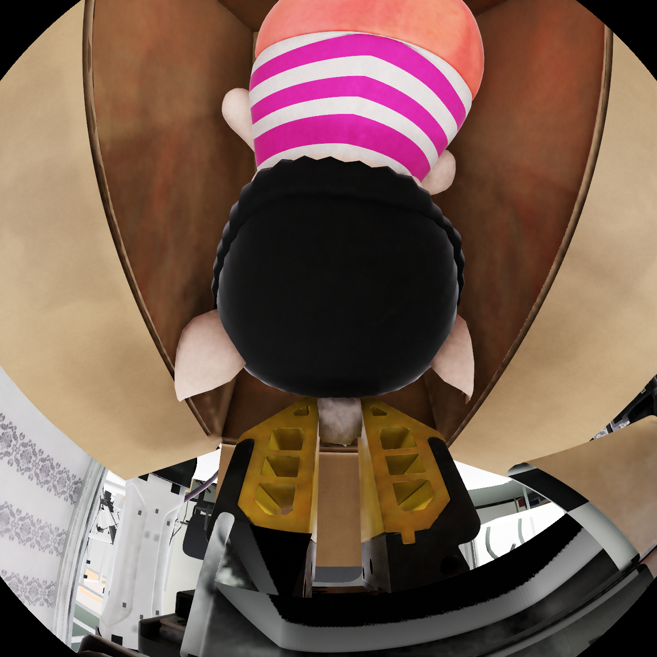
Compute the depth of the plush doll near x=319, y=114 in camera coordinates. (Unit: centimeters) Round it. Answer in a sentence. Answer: In this image, the depth of the plush doll near x=319, y=114 is roughly 6 cm.
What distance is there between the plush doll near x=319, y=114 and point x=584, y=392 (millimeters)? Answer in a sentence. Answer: The actual distance between the plush doll near x=319, y=114 and point x=584, y=392 is close to 135 mm.
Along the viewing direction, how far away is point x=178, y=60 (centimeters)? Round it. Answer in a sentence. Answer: From where the picture was taken, point x=178, y=60 is about 6 cm away.
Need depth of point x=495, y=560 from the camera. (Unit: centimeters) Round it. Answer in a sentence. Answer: In camera coordinates, point x=495, y=560 has a depth of 1 cm.
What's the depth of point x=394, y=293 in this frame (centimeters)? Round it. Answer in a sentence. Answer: Point x=394, y=293 appears at a camera distance of 8 cm.
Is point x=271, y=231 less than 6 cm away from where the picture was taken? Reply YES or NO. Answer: NO.
